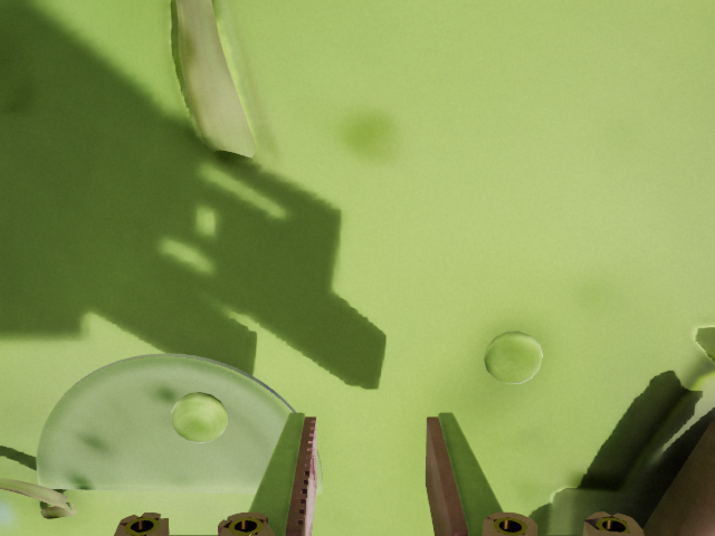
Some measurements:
Operator: how wide would u say the small green disc @ (512,364) is
(Unit: mm)
Robot: A gripper closing on the small green disc @ (512,364) needs an opening of about 16 millimetres.
Operator: How far away does the thin stalk @ (5,482) sit from the point where this was shot, in mm?
Robot: The distance from the camera to the thin stalk @ (5,482) comes out to 229 millimetres.
Operator: Tell me how far into the scene the dried husk strip @ (208,67) sits, measured from the camera. (Unit: mm)
Robot: In this image, the depth of the dried husk strip @ (208,67) is roughly 188 millimetres.
Operator: need distance the dried husk strip @ (208,67) to the thin stalk @ (5,482)
(Unit: mm)
Robot: In the real scene, the dried husk strip @ (208,67) and the thin stalk @ (5,482) are separated by 138 millimetres, point to point.
